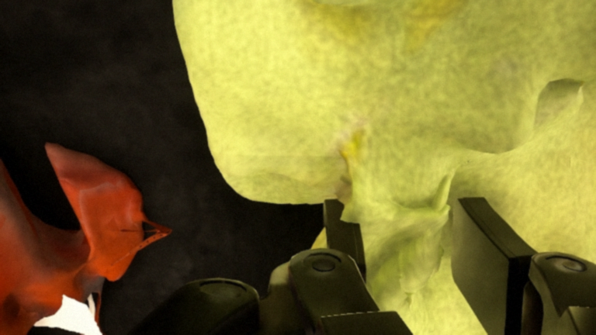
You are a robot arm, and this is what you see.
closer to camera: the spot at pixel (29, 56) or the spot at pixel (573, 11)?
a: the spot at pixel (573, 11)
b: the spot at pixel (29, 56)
a
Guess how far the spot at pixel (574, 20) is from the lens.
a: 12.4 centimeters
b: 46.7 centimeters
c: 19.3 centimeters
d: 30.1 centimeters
a
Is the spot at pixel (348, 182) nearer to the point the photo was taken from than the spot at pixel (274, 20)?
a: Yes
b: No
b
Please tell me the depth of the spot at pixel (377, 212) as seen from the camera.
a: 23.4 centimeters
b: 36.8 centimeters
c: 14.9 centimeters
c
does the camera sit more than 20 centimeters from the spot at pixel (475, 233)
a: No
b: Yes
a
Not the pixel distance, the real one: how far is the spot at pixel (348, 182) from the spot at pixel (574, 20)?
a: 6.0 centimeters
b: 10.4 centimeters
a
